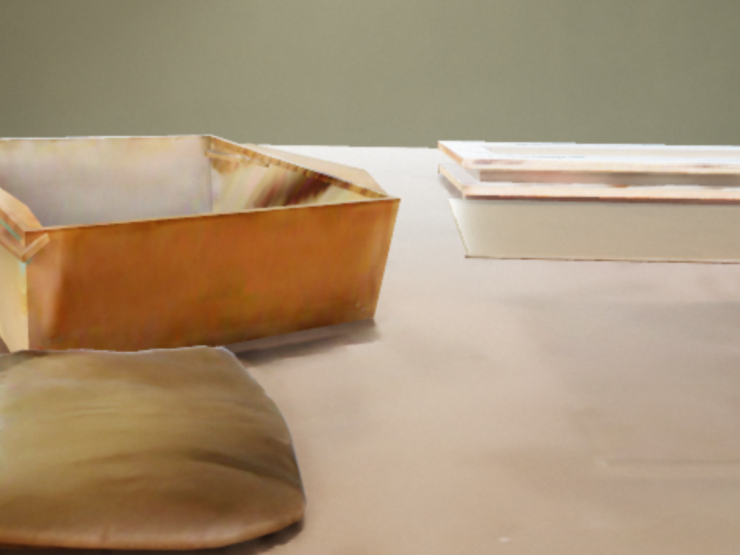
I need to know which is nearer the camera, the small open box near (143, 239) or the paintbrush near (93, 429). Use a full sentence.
In the depth comparison of the small open box near (143, 239) and the paintbrush near (93, 429), the closer one is the paintbrush.
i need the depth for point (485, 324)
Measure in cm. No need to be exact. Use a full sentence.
In camera coordinates, point (485, 324) has a depth of 43 cm.
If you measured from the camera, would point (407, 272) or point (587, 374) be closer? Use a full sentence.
Of point (587, 374) and point (407, 272), the one nearer the lens is point (587, 374).
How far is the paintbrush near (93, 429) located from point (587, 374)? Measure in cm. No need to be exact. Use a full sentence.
In the real scene, the paintbrush near (93, 429) and point (587, 374) are separated by 22 cm, point to point.
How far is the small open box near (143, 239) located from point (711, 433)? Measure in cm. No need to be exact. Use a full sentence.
The estimated distance from point (711, 433) to the small open box near (143, 239) is 24 cm.
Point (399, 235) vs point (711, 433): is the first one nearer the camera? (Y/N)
N
